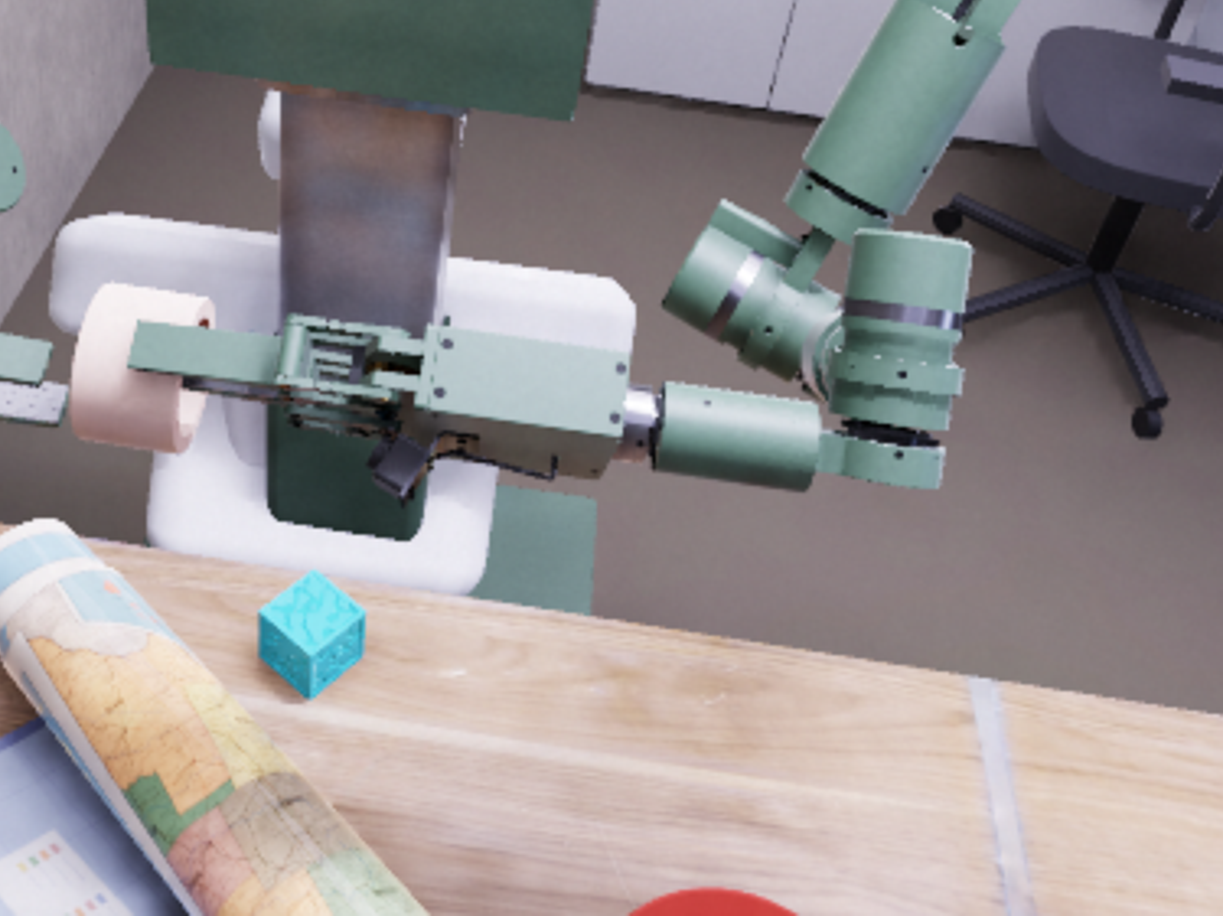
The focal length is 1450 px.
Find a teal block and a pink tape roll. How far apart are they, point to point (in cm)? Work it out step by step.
Teal block: pixel (304, 614), depth ≈ 95.0 cm
Pink tape roll: pixel (96, 409), depth ≈ 68.6 cm
Difference in the image plane ≈ 17.4 cm
Depth difference = 95.0 - 68.6 = 26.4 cm
Total distance = √(difference in the image plane² + depth difference²) = √(17.4² + 26.4²) = 31.6 cm
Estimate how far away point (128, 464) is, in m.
2.23
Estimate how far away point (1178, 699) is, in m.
2.10
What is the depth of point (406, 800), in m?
0.91
